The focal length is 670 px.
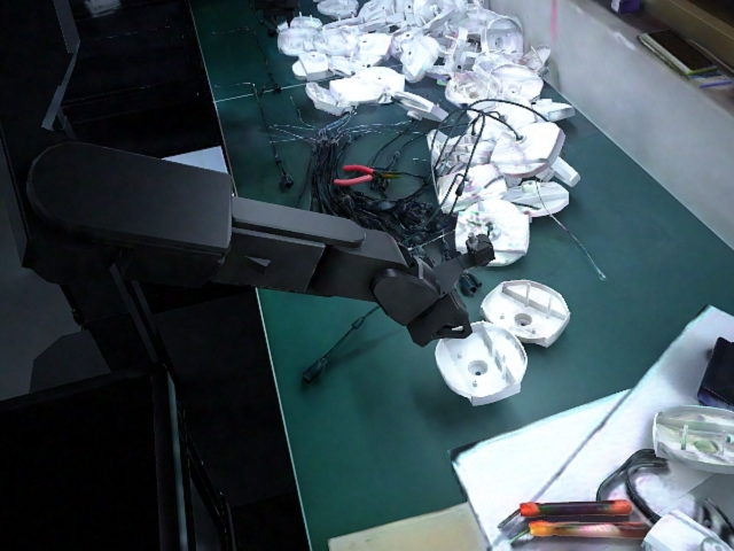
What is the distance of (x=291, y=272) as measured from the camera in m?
0.672

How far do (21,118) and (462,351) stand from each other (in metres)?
0.548

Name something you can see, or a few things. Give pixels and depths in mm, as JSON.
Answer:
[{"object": "white plastic housing", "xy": [458, 359], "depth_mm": 832}, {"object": "thin rectangular slab", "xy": [701, 64], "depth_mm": 1027}]

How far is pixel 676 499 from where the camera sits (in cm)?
71.8

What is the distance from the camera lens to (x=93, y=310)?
1.192 meters

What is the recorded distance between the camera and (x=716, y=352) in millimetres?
829

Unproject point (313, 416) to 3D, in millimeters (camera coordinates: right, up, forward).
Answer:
(-68, -178, 843)

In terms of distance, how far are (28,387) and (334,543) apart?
59.22 inches

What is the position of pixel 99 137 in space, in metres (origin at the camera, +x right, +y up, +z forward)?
(-0.879, 0.453, 2.184)

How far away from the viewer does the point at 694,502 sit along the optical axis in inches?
28.18

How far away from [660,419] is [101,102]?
1.913 metres

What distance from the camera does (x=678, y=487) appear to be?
0.729 m

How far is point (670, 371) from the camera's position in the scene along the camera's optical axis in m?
0.845

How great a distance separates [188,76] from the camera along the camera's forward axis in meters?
2.137

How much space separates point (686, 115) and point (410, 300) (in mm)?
623

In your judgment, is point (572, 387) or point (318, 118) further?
point (318, 118)

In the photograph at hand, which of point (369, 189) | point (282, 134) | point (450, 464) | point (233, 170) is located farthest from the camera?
point (282, 134)

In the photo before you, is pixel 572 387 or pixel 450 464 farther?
pixel 572 387
